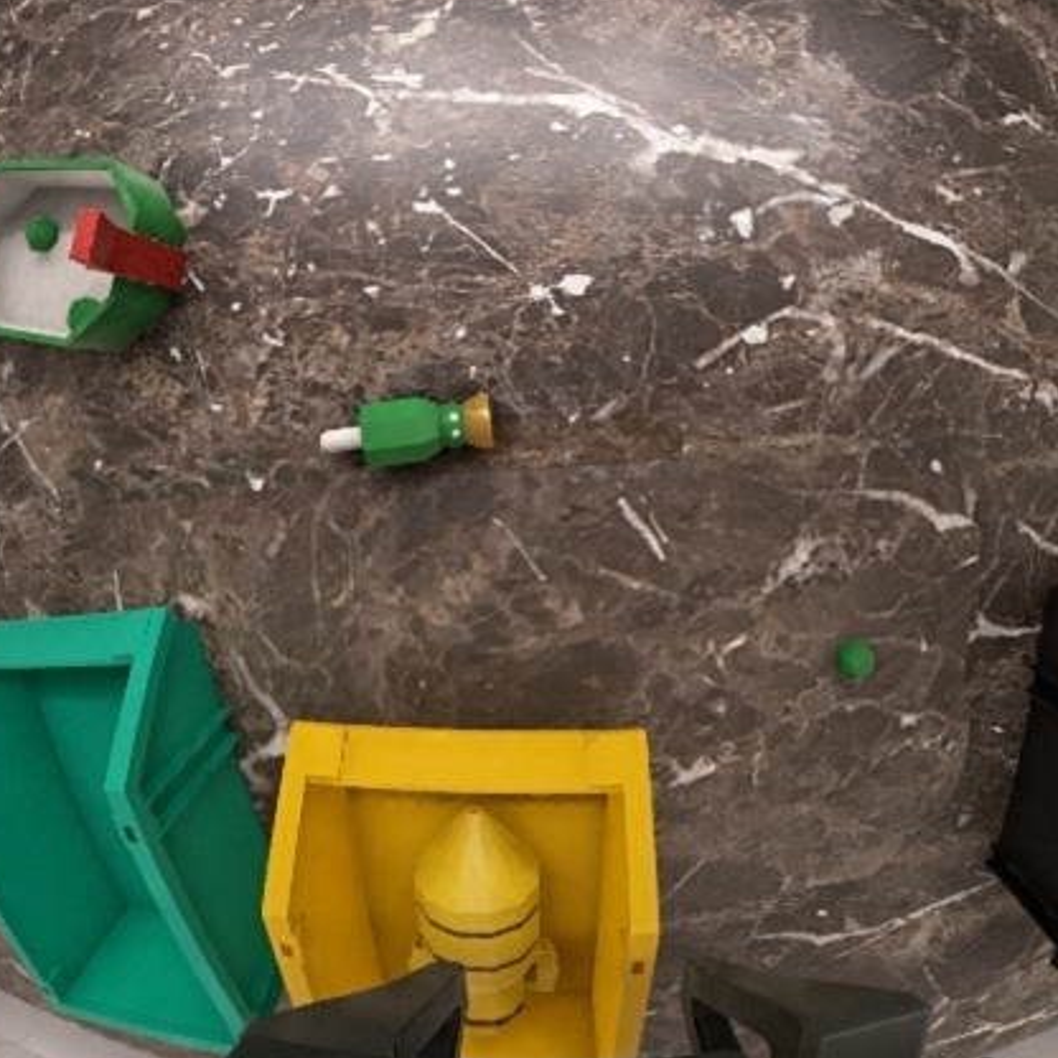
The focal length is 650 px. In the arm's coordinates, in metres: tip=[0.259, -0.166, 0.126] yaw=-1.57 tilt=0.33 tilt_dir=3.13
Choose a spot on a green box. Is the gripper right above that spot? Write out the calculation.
Green box: at (136, 250)
Going straight down, the gripper lands at: (558, 764)
Gap right in the picture ≈ -0.135 m
Gap up in the picture ≈ 0.186 m
Picture right, in the arm's axes = (cos(yaw), sin(yaw)) = (cos(-1.57), sin(-1.57)) = (0.001, -1.000)
Picture up, in the arm's axes = (-sin(yaw), cos(yaw)) = (1.000, 0.001)
Move = gap right * picture right + gap up * picture up = -0.135 * (0.001, -1.000) + 0.186 * (1.000, 0.001) = (0.186, 0.135) m
Target = tip + move = (0.259, -0.166) + (0.186, 0.135) = (0.445, -0.031) m
Length of the move = sqrt(0.186^2 + 0.135^2) = 0.230 m
Lined up (within 0.02 m)? 0.230 >= 0.02, so no
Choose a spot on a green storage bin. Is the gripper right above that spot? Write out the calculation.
Green storage bin: at (146, 843)
Going straight down, the gripper lands at: (558, 764)
Gap right in the picture ≈ -0.127 m
Gap up in the picture ≈ 0.008 m, after correcting for the viewing angle (in raw pixels, the point is below the landing spot)
Picture right, in the arm's axes = (cos(yaw), sin(yaw)) = (cos(-1.57), sin(-1.57)) = (0.001, -1.000)
Picture up, in the arm's axes = (-sin(yaw), cos(yaw)) = (1.000, 0.001)
Move = gap right * picture right + gap up * picture up = -0.127 * (0.001, -1.000) + 0.008 * (1.000, 0.001) = (0.008, 0.127) m
Target = tip + move = (0.259, -0.166) + (0.008, 0.127) = (0.267, -0.039) m
Length of the move = sqrt(0.008^2 + 0.127^2) = 0.127 m
Lined up (within 0.02 m)? 0.127 >= 0.02, so no
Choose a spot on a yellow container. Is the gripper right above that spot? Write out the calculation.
Yellow container: at (489, 893)
Going straight down, the gripper lands at: (558, 764)
Gap right in the picture ≈ -0.025 m
Gap up in the picture ≈ -0.029 m
Picture right, in the arm's axes = (cos(yaw), sin(yaw)) = (cos(-1.57), sin(-1.57)) = (0.001, -1.000)
Picture up, in the arm's axes = (-sin(yaw), cos(yaw)) = (1.000, 0.001)
Move = gap right * picture right + gap up * picture up = -0.025 * (0.001, -1.000) + (-0.029) * (1.000, 0.001) = (-0.029, 0.025) m
Target = tip + move = (0.259, -0.166) + (-0.029, 0.025) = (0.230, -0.141) m
Length of the move = sqrt((-0.029)^2 + 0.025^2) = 0.038 m
Lined up (within 0.02 m)? 0.038 >= 0.02, so no
